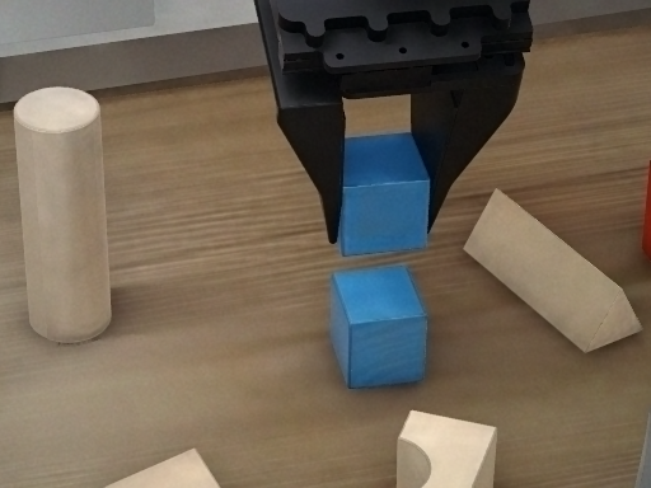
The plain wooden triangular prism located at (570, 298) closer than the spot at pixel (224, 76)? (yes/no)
yes
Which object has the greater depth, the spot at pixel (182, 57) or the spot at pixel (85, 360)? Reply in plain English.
As for the spot at pixel (182, 57) and the spot at pixel (85, 360), the farther away is the spot at pixel (182, 57).
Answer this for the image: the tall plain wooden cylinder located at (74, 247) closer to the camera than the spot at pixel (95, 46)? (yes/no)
yes
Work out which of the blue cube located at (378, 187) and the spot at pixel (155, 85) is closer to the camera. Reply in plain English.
The blue cube located at (378, 187) and the spot at pixel (155, 85) differ in depth, and the closer of them is the blue cube located at (378, 187).
